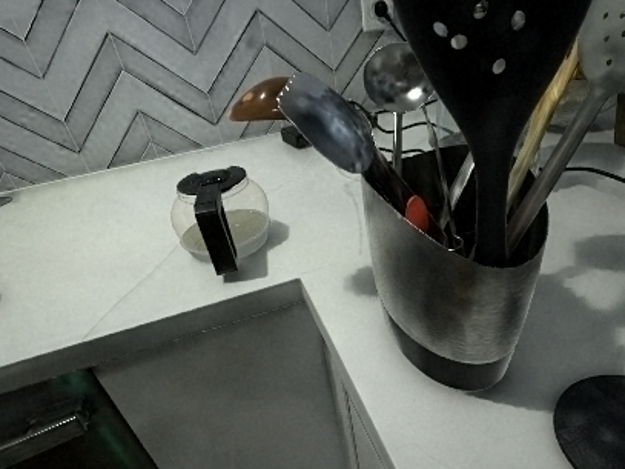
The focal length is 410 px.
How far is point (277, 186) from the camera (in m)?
0.75
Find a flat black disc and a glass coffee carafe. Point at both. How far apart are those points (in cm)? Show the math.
Flat black disc: pixel (608, 429), depth ≈ 29.4 cm
Glass coffee carafe: pixel (211, 225), depth ≈ 46.5 cm
Offset in the image plane ≈ 37.8 cm
Depth offset = 46.5 - 29.4 = 17.1 cm
Distance = √(offset in the image plane² + depth offset²) = √(37.8² + 17.1²) = 41.5 cm
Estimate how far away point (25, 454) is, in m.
0.48
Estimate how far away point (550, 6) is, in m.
0.13
